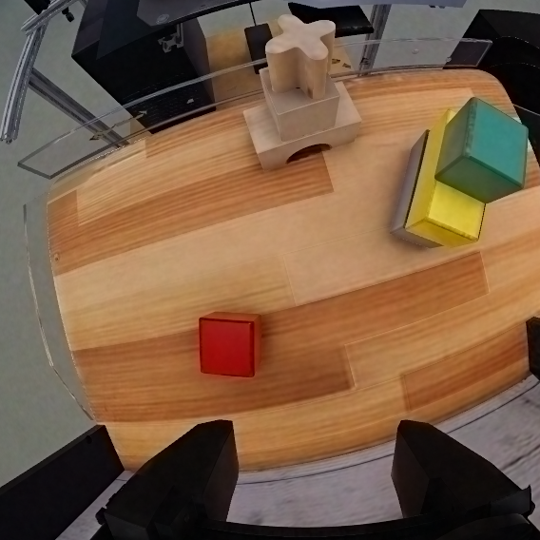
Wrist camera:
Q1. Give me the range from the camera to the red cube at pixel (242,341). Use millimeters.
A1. 144 millimetres.

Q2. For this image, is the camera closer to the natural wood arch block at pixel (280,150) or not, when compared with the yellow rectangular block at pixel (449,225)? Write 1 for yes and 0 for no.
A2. 0

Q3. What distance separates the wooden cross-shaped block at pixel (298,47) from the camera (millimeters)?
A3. 85 millimetres.

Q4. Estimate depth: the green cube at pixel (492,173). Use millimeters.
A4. 77 millimetres.

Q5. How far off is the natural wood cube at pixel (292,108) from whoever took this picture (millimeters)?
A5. 113 millimetres.

